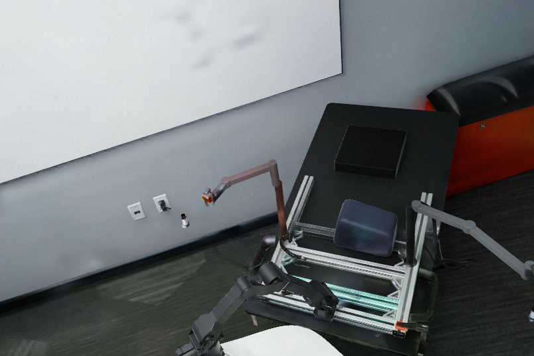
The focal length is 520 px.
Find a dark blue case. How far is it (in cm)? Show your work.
Location: (361, 233)
Opposite edges: (337, 221), (396, 234)
Size in the image = √((396 - 337)² + (234 - 221)²) = 60 px
Actual size ≈ 20.4 cm
Depth = focal length × actual size / size in the image = 520 × 20.4 / 60 = 176.8 cm
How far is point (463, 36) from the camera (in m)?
2.526
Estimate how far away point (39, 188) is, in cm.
254.2
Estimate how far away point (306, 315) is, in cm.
180.2
